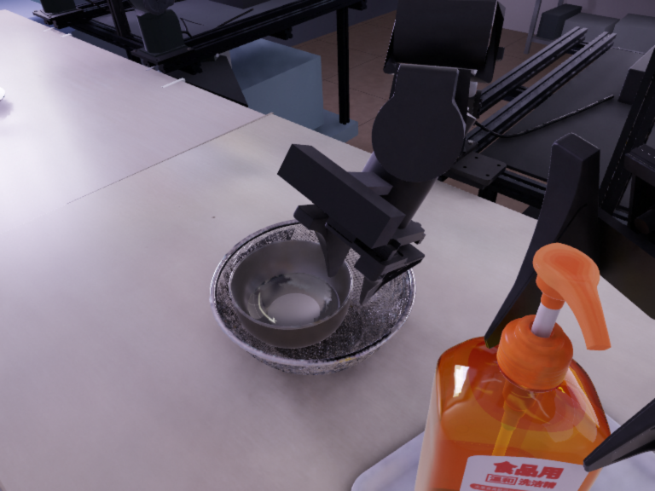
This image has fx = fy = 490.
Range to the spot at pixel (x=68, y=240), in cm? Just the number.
70.8
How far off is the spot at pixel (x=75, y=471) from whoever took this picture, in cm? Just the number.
44.6
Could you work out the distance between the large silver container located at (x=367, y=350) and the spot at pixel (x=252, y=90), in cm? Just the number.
140.5
